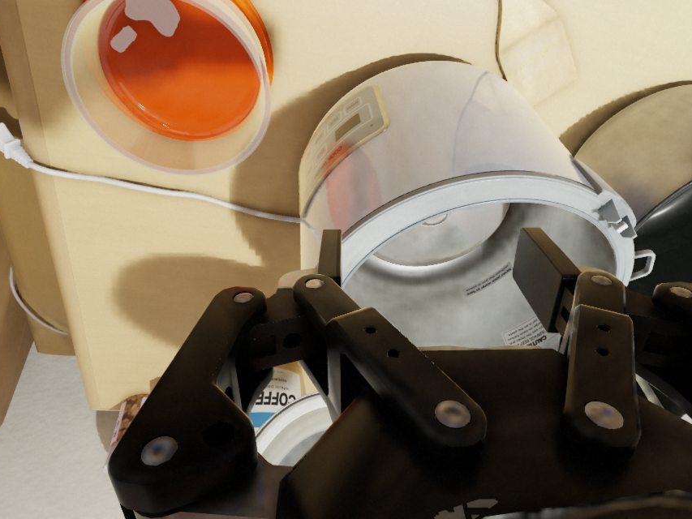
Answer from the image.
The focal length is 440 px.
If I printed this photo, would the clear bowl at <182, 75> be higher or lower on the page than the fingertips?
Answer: higher
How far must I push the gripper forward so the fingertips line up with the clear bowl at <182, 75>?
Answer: roughly 10.5 inches
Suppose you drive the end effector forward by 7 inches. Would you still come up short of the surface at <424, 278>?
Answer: yes
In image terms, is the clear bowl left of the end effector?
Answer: yes
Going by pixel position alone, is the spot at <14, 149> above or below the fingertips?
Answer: above
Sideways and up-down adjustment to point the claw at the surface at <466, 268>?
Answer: 4.3 inches right and 7.1 inches down
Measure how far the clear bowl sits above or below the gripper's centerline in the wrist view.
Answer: 1.4 inches up
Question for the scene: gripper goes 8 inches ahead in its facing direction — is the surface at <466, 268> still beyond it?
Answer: yes
